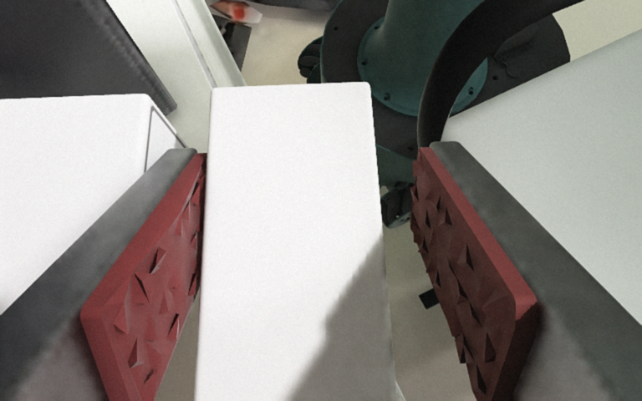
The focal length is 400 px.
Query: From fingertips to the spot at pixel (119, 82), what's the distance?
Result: about 0.122 metres
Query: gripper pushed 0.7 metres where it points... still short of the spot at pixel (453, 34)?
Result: no
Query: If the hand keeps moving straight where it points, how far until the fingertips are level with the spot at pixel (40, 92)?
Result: about 0.072 metres
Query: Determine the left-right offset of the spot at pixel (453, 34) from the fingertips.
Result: right: 0.140 metres
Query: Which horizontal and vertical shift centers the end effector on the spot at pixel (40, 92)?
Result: left: 0.095 metres, up: 0.002 metres
